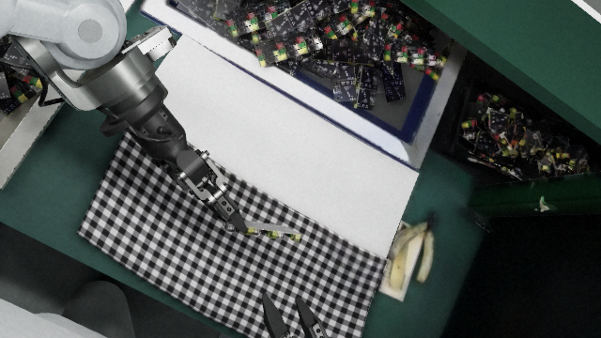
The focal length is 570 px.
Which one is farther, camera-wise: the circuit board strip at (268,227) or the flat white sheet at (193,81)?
The flat white sheet

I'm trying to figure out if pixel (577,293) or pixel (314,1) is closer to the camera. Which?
Pixel (577,293)

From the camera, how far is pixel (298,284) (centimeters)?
89.6 centimeters

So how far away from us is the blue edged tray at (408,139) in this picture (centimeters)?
100.0 centimeters

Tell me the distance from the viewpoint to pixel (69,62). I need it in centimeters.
54.9 centimeters

